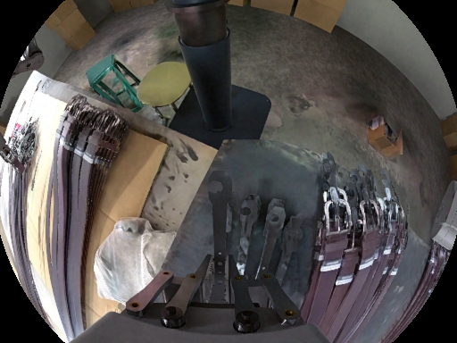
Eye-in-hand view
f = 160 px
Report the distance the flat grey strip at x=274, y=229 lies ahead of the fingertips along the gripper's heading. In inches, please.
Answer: Roughly 2.7 in.
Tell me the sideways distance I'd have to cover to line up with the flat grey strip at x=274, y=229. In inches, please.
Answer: I'd say 3.0 in right.
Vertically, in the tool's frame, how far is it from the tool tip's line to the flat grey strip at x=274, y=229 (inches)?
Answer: About 0.9 in up.
